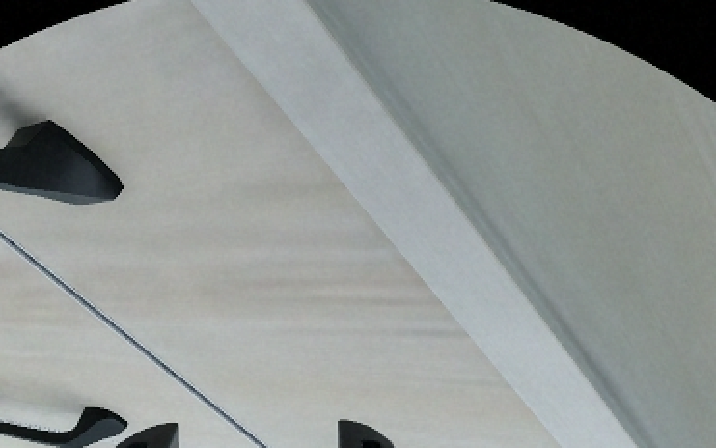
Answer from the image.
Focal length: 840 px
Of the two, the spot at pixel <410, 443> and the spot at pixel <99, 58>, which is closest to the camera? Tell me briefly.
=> That's the spot at pixel <99, 58>.
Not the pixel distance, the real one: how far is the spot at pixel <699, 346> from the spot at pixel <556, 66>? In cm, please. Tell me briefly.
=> roughly 9.0 cm
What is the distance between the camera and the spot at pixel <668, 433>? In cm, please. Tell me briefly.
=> 19.6 cm from the camera.
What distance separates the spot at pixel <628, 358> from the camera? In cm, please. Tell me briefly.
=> The camera is 18.2 cm from the spot at pixel <628, 358>.
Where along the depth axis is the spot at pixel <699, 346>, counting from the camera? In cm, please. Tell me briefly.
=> Maybe 21.3 cm.
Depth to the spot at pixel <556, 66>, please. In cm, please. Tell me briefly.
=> It's 16.6 cm away.
